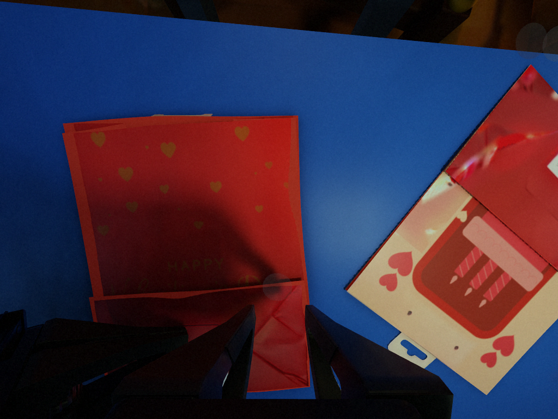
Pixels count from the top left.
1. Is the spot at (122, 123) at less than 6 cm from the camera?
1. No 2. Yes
1. No
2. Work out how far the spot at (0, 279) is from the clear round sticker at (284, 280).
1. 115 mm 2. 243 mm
2. 243 mm
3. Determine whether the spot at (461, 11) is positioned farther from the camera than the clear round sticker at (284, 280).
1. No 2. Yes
2. Yes
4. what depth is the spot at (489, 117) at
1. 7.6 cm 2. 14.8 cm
2. 14.8 cm
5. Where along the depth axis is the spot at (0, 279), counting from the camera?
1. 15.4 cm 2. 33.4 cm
1. 15.4 cm
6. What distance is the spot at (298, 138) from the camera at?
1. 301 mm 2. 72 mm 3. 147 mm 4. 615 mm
3. 147 mm
